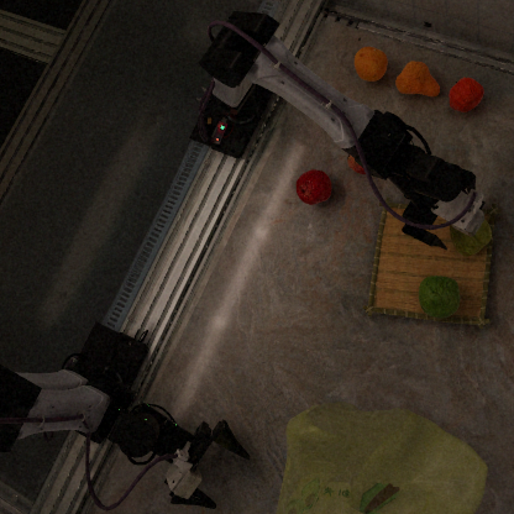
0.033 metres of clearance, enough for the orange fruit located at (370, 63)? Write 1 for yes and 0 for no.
0

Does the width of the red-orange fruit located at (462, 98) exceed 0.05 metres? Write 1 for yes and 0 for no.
1

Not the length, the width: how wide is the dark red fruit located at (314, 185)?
0.069 metres.

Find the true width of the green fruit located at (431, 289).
0.067 metres.

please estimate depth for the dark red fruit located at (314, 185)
1.124 metres.

